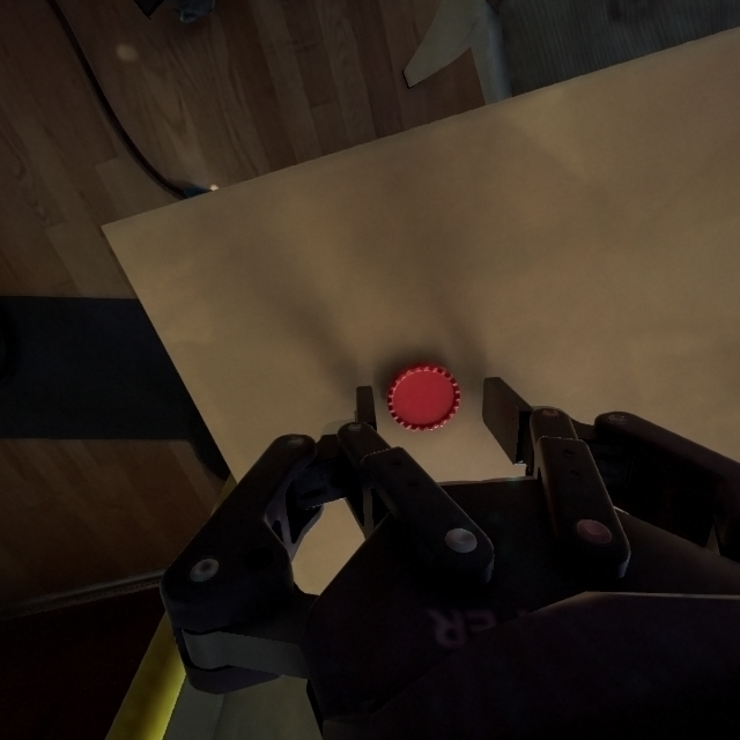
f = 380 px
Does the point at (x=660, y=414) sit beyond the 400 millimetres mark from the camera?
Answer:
Nope.
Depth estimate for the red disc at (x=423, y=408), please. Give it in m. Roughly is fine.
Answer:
0.17 metres.
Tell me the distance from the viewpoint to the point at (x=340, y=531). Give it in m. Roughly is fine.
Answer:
0.21 metres.
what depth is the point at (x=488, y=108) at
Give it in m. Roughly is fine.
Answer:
0.13 metres.
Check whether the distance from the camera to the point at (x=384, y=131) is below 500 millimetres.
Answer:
Nope.
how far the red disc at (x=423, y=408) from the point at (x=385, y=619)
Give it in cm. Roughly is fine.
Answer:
11 centimetres.
